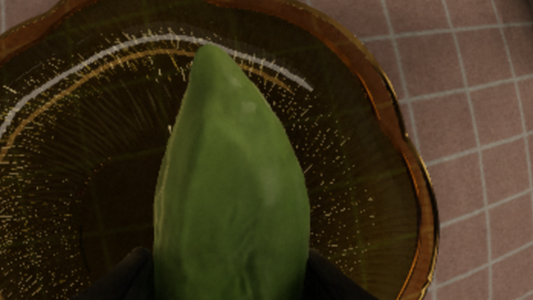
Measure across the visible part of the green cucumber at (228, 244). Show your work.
Real size ≈ 4.3 cm
Edge pixels: (154, 242), (308, 247)
Size in the image = √((308 − 154)² + (247 − 242)²) = 154 px
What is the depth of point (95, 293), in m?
0.080
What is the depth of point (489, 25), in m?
0.201
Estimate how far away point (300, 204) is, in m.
0.098
